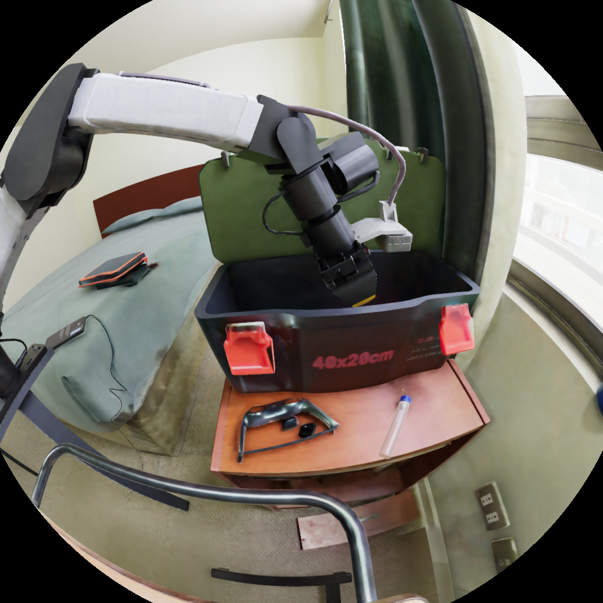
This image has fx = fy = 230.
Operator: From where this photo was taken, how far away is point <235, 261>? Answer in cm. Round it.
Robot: 39
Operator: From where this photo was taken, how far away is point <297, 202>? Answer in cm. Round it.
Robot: 24
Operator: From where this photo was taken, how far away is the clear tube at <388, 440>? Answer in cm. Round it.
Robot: 25
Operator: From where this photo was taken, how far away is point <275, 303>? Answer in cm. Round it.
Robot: 43
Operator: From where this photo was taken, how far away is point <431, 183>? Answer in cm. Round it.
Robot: 33
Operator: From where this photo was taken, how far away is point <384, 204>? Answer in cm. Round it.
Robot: 28
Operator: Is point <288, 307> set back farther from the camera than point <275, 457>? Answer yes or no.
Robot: Yes
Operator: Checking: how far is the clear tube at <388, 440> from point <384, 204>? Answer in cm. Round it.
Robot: 31
